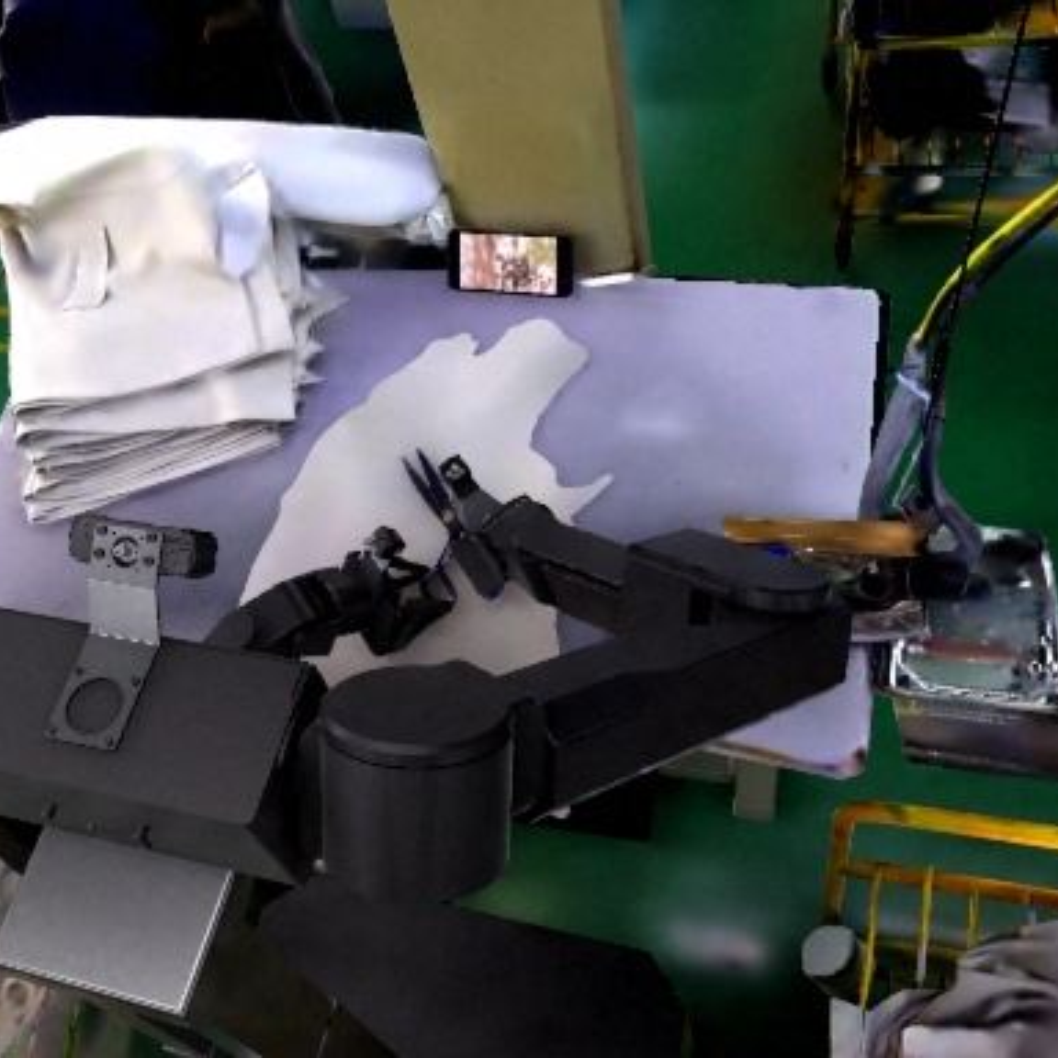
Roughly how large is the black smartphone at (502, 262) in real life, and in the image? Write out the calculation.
Physical size ~ 16.9 cm
Opposite edges: (446, 259), (575, 266)
Apparent size = sqrt((575 - 446)**2 + (266 - 259)**2) = 129 px
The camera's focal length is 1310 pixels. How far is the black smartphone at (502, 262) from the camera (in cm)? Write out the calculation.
Depth = focal length * physical size / apparent size = 1310 * 16.9 / 129 = 171.6 cm
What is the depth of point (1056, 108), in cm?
218.2
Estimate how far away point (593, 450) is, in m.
1.517
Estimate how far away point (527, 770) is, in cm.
82.5
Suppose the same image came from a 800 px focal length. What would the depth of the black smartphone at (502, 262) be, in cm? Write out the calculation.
Depth = focal length * physical size / apparent size = 800 * 16.9 / 129 = 104.8 cm
